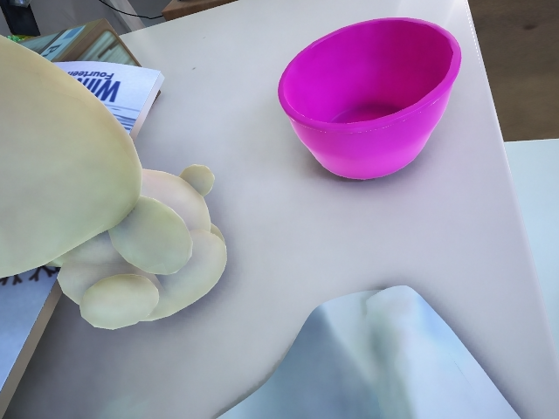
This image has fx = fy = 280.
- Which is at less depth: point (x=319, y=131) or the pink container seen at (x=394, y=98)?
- point (x=319, y=131)
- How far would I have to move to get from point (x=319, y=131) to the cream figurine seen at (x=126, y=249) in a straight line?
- 6.2 centimetres
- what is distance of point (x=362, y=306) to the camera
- 8.6 centimetres
